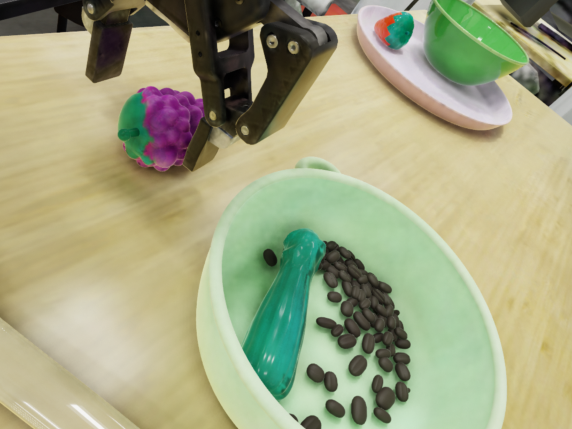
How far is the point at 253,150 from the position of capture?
1.035 ft

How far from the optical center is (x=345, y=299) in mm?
261

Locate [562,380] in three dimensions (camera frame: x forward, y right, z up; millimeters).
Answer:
(309, 199, -120)

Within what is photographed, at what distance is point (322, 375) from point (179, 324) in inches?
3.00

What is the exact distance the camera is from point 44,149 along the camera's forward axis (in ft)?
0.769

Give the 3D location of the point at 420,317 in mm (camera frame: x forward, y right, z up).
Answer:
(260, 82, -63)

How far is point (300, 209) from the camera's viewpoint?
257 mm

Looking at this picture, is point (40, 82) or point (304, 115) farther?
point (304, 115)

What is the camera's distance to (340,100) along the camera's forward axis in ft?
1.403

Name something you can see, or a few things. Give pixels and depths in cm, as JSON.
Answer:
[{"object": "teal elongated toy", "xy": [288, 291], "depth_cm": 21.1}, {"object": "green bowl", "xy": [464, 36], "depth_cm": 52.9}]

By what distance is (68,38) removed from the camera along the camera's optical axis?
30.2 cm

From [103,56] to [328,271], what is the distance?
0.180m

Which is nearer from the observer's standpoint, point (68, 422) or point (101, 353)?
point (68, 422)

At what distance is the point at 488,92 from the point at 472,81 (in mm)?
65

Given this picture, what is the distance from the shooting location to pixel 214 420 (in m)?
0.186

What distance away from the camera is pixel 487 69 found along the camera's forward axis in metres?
0.551

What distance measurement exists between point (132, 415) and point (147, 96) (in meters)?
0.161

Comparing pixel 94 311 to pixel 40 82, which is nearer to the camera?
pixel 94 311
